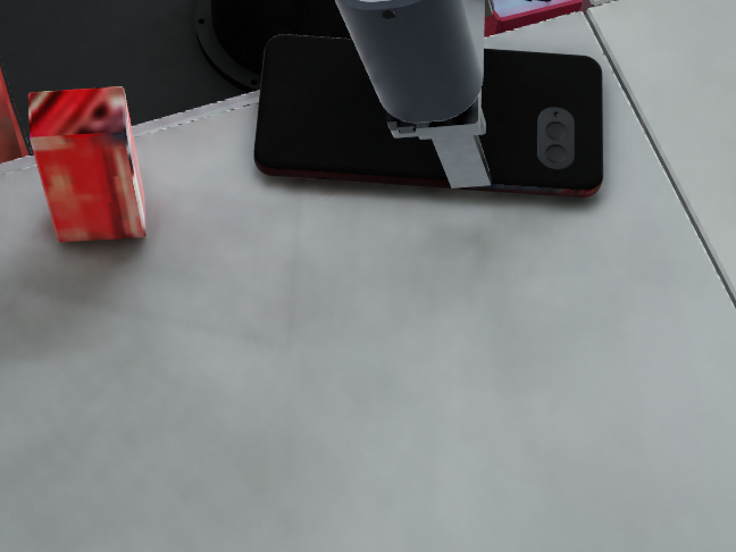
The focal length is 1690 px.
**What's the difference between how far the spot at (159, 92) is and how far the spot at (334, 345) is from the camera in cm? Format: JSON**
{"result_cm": 87.1}

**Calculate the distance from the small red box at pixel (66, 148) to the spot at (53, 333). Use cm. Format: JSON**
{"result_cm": 9.7}

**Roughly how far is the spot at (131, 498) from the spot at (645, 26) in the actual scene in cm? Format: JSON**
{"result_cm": 35.7}

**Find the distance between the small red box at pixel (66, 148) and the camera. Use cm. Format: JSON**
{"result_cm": 72.1}

